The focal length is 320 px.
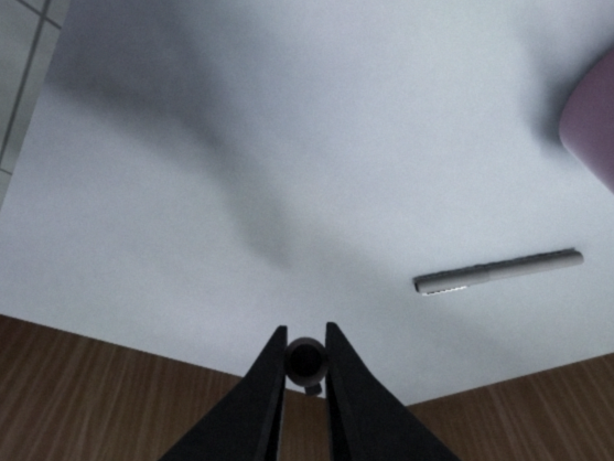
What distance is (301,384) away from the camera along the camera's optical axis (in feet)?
0.300

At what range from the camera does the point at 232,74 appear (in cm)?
16.1

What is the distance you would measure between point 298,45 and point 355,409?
15.6 cm

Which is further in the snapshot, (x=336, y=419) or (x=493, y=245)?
(x=493, y=245)

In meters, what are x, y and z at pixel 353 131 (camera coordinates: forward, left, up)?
(0.190, -0.028, 0.060)

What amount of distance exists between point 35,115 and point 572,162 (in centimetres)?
33.4

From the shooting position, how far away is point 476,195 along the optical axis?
0.770 ft

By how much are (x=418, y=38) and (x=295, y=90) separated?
65mm

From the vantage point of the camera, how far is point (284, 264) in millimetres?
284

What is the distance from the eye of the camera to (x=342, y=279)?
30.7 centimetres

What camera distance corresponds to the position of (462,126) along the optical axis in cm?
19.2

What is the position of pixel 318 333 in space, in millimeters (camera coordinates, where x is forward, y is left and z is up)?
(392, -13, -126)

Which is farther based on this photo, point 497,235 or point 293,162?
point 497,235

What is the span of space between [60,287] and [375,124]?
0.320 m

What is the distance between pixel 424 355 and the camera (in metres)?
0.458

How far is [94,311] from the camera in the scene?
12.97 inches

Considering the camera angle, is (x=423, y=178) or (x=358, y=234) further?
(x=358, y=234)
